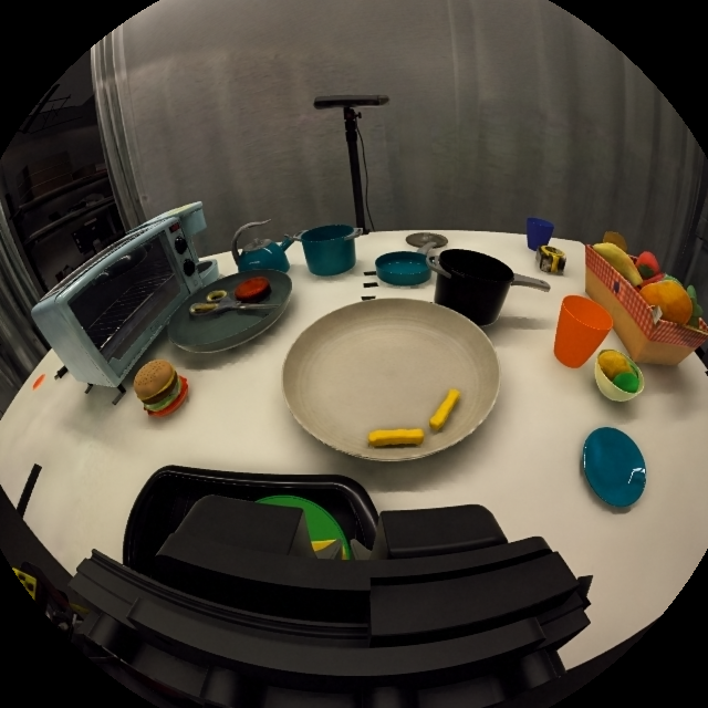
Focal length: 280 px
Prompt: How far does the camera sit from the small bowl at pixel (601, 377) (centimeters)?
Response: 24.7

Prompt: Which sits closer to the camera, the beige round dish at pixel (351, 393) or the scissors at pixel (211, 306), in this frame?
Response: beige round dish

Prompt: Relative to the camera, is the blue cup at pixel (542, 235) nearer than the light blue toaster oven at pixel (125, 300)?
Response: no

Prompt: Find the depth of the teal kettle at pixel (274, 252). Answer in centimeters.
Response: 56.2

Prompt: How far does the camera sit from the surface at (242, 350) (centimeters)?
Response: 40.8

